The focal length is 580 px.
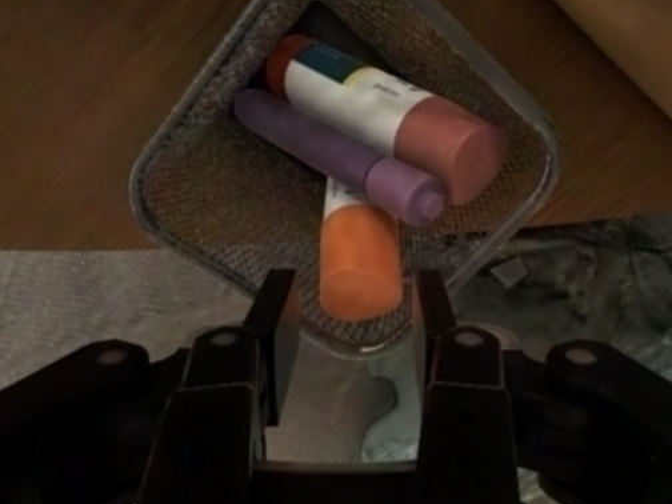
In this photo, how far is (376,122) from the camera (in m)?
0.190

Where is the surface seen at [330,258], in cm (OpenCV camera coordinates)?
(-0.1, 0.2, 18.4)

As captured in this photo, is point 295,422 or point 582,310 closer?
point 582,310

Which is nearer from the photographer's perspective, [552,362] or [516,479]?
[516,479]

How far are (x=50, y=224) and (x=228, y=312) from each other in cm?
54.1

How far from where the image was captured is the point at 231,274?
0.173 metres

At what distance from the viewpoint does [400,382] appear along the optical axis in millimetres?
857

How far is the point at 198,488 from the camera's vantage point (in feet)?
0.214

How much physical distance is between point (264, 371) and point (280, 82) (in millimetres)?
146

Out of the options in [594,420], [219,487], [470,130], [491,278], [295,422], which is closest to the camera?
[219,487]

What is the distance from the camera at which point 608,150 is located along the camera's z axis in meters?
0.283

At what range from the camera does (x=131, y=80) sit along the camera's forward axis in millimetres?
249

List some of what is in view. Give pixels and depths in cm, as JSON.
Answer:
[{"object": "pink capped glue", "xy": [343, 84], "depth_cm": 20.2}]

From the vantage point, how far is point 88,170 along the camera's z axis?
0.265 m

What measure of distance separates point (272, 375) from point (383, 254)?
7.7cm

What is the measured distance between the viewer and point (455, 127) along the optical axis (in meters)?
0.169

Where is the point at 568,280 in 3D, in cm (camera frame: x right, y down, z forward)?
(31.8, 3.9, 77.2)

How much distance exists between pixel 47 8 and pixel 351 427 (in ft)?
2.512
